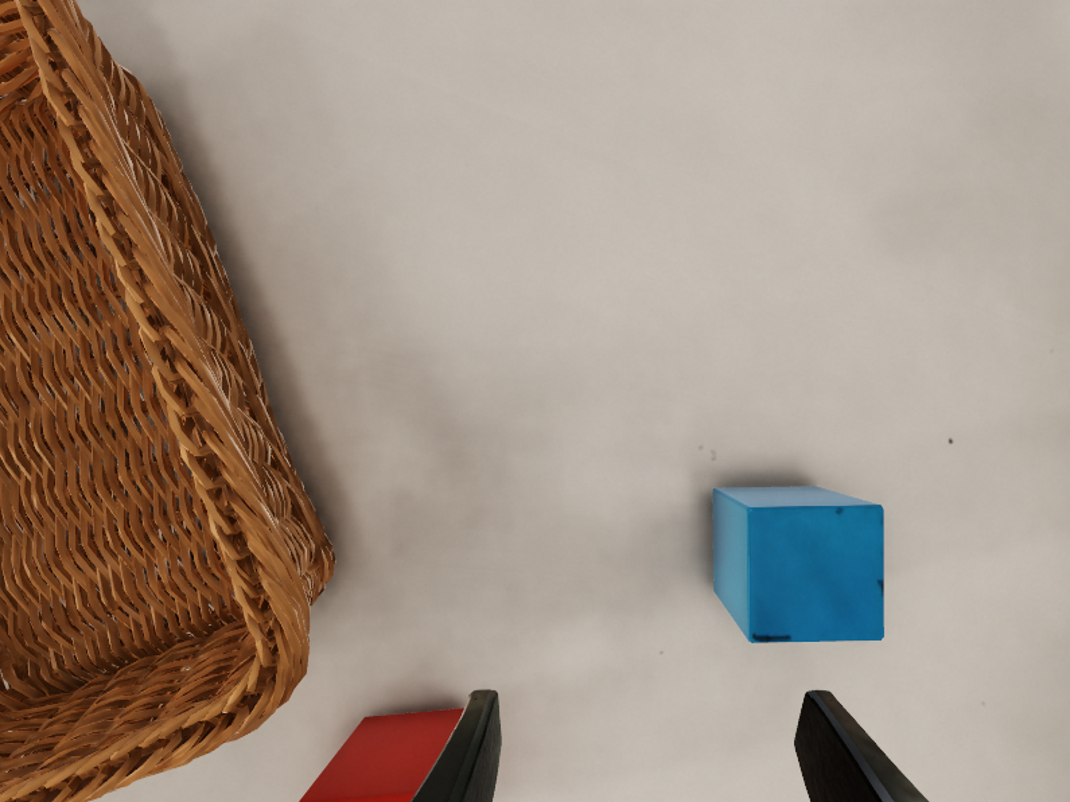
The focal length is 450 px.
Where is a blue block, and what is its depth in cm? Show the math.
Position in the image: (816, 572)
Endpoints: (713, 565), (884, 563)
Apparent size = √((884 − 713)² + (565 − 563)²) = 171 px
Real size ≈ 6.6 cm
Distance from the camera = focal length × real size / apparent size = 450 × 6.6 / 171 = 17.4 cm
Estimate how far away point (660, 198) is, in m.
0.208
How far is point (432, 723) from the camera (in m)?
0.202
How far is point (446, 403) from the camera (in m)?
0.209
